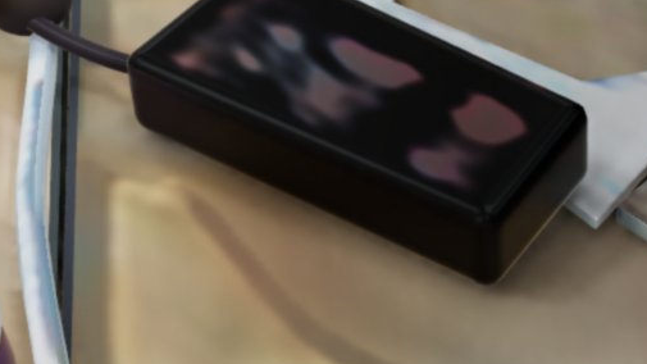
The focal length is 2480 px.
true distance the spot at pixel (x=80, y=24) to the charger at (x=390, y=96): 0.14m.
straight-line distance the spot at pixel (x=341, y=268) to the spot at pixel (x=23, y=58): 0.16m.
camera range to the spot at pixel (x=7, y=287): 0.70m.
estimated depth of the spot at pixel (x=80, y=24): 0.81m.
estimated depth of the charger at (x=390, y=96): 0.71m.
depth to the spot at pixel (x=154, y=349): 0.67m.
